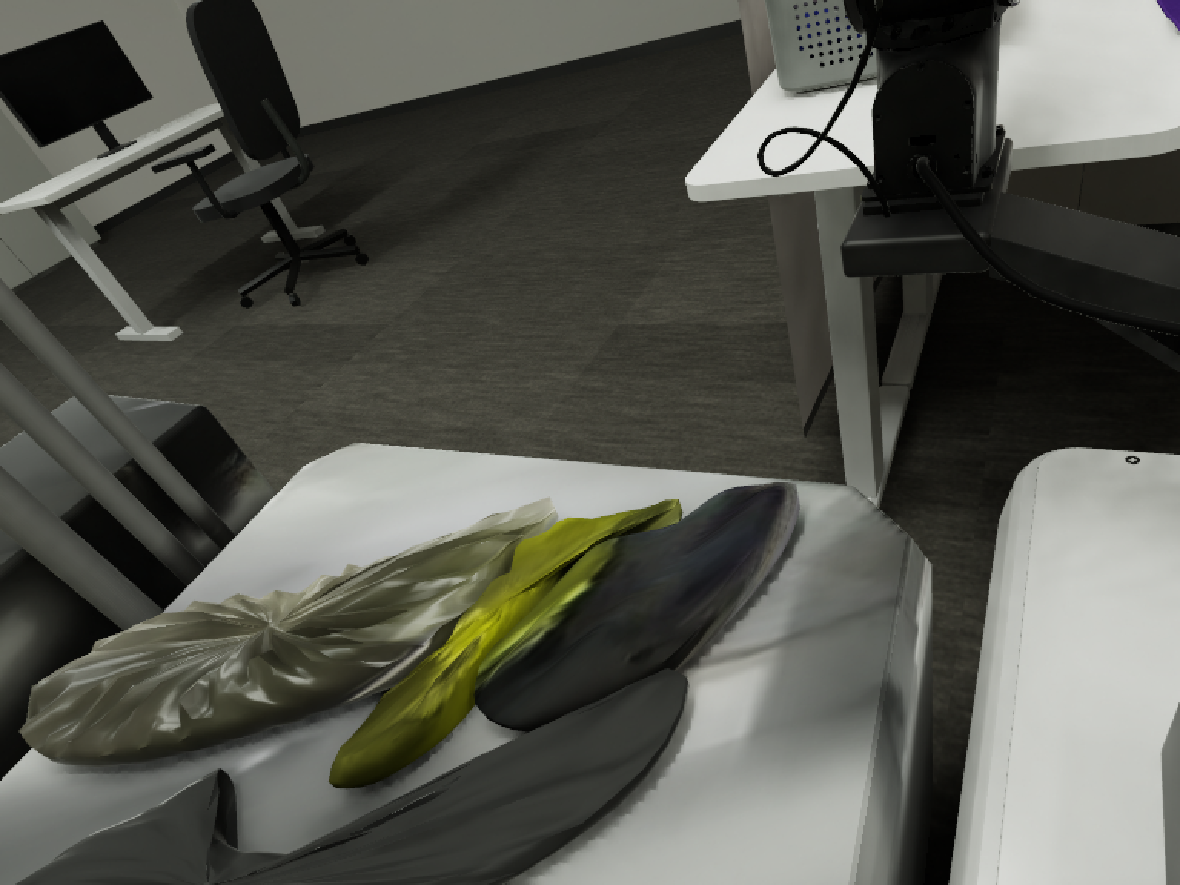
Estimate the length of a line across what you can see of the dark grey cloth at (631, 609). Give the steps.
Physical size ≈ 25.9 cm
Edge pixels: (478, 674), (788, 543)
Size in pixels = sqrt((788 - 478)^2 + (674 - 543)^2) = 337 px
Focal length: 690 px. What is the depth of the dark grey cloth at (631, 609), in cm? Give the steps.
Distance = focal length * physical size / size in pixels = 690 * 25.9 / 337 = 53.0 cm
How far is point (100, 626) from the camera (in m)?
0.799
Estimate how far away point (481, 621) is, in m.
0.552
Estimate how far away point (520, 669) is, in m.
0.502
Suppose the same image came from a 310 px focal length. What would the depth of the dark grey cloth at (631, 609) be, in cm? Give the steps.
Distance = focal length * physical size / size in pixels = 310 * 25.9 / 337 = 23.8 cm
